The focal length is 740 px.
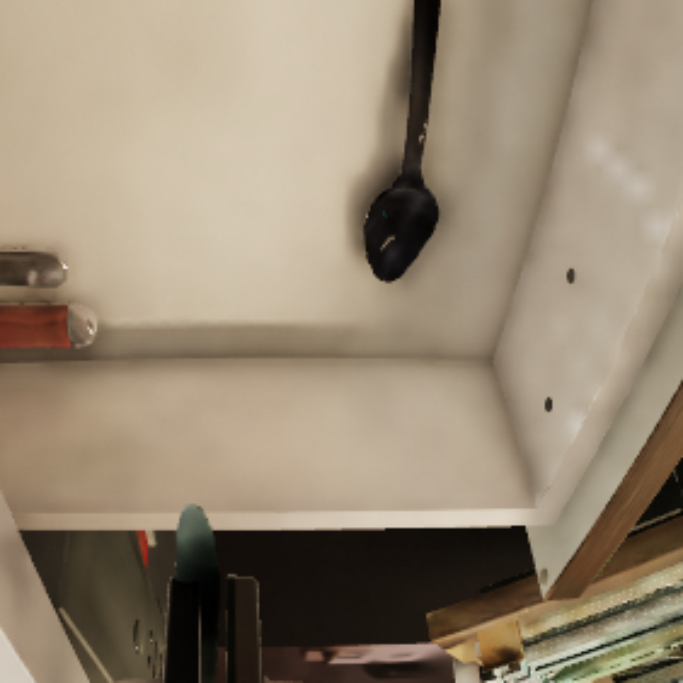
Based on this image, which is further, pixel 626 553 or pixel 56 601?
pixel 626 553

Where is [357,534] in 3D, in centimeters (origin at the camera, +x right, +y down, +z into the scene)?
(4.3, 46.5, 175.8)

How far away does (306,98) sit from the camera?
0.26m

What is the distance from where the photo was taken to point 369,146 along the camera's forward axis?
0.913ft

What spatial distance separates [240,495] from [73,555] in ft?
0.32

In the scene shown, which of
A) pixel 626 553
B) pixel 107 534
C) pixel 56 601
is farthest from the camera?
pixel 626 553

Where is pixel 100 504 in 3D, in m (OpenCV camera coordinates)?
(-0.096, 0.064, 0.278)

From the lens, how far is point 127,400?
320mm

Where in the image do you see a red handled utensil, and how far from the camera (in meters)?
(27, 323), 0.302 meters

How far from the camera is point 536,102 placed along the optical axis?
0.888ft

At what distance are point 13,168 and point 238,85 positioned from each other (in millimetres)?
92

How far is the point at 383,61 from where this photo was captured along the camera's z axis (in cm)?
25.5

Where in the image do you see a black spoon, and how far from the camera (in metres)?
[410,204], 0.292 metres

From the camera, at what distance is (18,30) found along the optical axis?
8.92 inches

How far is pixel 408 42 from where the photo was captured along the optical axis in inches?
9.86

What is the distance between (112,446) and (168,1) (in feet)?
0.59

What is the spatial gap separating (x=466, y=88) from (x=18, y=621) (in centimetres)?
25.1

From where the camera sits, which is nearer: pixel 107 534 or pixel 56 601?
pixel 56 601

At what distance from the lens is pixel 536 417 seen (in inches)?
12.09
